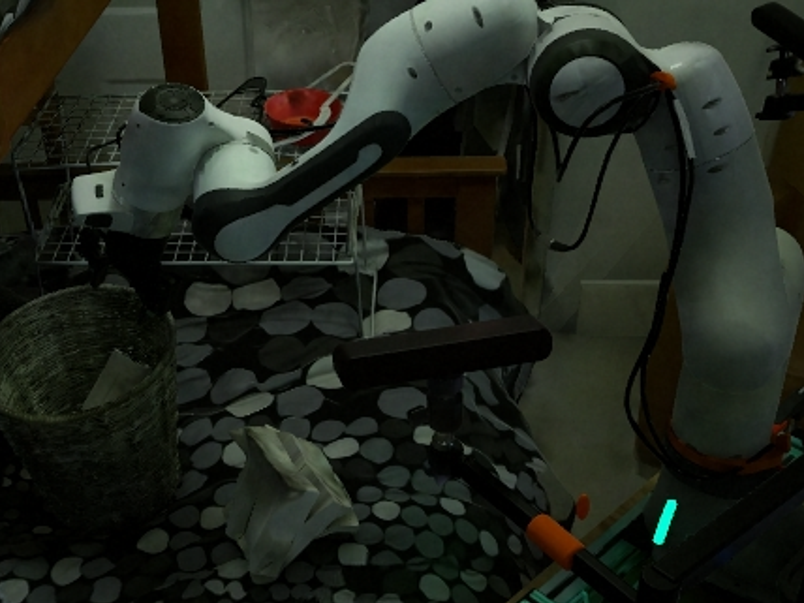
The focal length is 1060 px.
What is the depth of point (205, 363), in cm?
179.3
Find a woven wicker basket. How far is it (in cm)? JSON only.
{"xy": [38, 442], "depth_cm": 137.8}
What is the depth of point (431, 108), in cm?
110.7
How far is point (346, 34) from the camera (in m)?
2.967
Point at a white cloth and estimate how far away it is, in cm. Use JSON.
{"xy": [282, 487], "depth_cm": 131.2}
